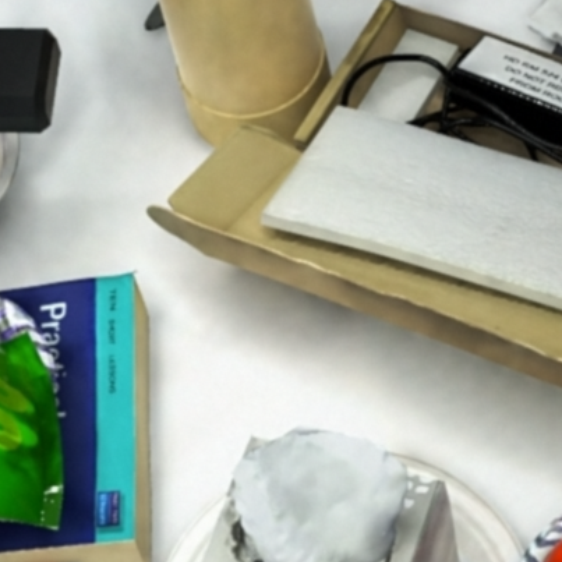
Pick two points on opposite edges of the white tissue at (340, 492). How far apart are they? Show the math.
Physical size ≈ 9.1 cm
Opposite edges: (251, 539), (401, 461)
Size in the image = √((401 - 251)² + (539 - 461)²) = 169 px
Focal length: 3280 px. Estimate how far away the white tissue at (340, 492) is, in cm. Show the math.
Distance from the camera = focal length · physical size / size in the image = 3280 · 9.1 / 169 = 176.6 cm
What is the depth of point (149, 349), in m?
2.040
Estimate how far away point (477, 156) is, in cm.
199.6
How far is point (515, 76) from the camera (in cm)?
202.9
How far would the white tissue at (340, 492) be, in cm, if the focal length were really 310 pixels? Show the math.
Distance from the camera = focal length · physical size / size in the image = 310 · 9.1 / 169 = 16.7 cm
